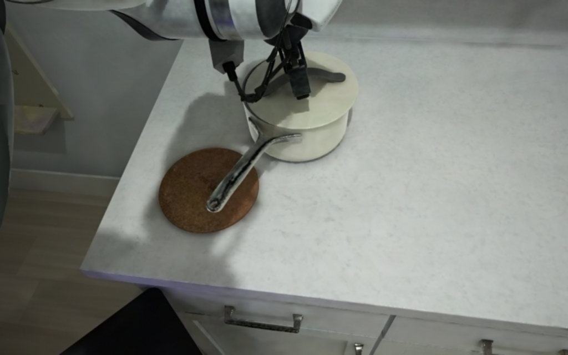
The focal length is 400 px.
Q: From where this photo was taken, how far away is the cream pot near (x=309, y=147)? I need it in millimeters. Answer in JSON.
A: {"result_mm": 704}
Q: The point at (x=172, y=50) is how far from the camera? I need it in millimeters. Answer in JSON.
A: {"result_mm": 1120}
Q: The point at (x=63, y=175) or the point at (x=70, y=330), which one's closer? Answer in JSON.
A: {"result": "point at (x=70, y=330)"}
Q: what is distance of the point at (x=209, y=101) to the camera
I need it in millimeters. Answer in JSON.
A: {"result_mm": 865}
